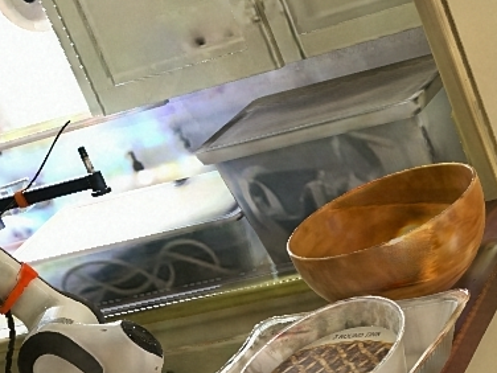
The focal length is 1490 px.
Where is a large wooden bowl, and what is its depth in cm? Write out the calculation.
Pixel: (409, 228)
Edges: (292, 261), (484, 217)
Size in pixels = sqrt((484 - 292)^2 + (261 - 217)^2) = 197 px
Actual size: about 25.6 cm
Distance = focal length * actual size / size in pixels = 1490 * 25.6 / 197 = 193.6 cm
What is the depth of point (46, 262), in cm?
298.1
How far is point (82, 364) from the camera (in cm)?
190.5
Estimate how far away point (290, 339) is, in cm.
190.3
